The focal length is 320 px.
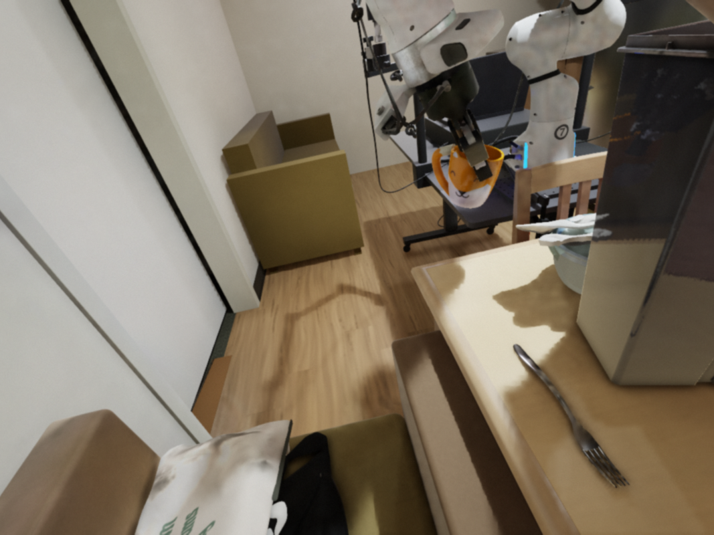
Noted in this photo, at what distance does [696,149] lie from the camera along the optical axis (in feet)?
0.788

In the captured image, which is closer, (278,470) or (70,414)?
(278,470)

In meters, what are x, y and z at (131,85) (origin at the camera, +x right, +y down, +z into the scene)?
(-0.900, -0.726, 1.299)

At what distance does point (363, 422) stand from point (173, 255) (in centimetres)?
126.3

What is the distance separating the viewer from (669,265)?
0.289m

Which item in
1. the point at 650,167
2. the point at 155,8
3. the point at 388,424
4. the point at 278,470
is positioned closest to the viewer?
the point at 650,167

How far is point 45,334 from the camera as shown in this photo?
65.1cm

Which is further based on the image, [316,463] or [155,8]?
[155,8]

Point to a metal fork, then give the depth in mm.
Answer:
(587, 439), 350 mm

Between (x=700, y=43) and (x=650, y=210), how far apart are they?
5.11 inches

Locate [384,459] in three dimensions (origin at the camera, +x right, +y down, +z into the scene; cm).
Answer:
(5.5, 39.0, 65.8)

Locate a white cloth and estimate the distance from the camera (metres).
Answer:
(580, 223), 0.546 metres

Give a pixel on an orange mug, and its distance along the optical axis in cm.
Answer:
[466, 188], 54.1 cm

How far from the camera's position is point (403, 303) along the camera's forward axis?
69.24 inches

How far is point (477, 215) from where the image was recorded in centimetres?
88.6

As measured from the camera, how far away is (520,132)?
1251 millimetres

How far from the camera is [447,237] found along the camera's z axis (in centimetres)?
223.7

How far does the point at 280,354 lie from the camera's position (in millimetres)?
1611

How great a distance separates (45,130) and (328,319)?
1.309m

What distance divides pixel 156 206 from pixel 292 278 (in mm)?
903
